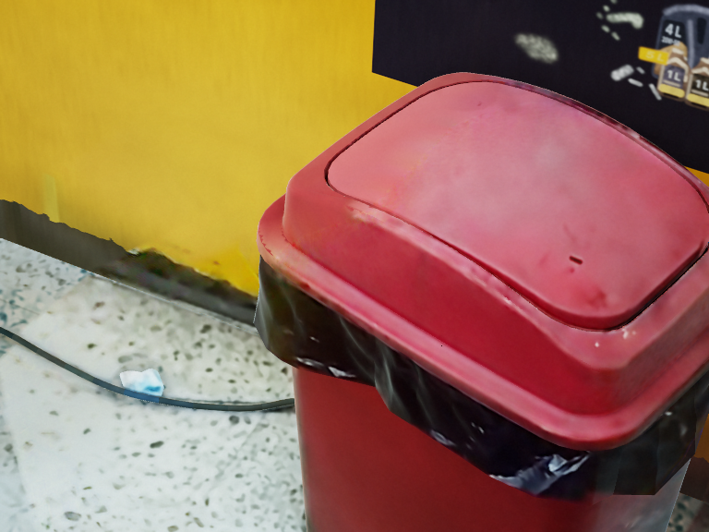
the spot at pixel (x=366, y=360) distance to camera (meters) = 1.56
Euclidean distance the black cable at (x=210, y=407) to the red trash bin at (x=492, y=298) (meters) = 0.69
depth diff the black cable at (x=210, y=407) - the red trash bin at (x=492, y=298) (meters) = 0.61
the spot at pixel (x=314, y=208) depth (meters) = 1.54
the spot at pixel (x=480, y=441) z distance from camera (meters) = 1.48
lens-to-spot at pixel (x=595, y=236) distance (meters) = 1.48
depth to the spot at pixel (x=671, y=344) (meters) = 1.47
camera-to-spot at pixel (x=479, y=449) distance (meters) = 1.48
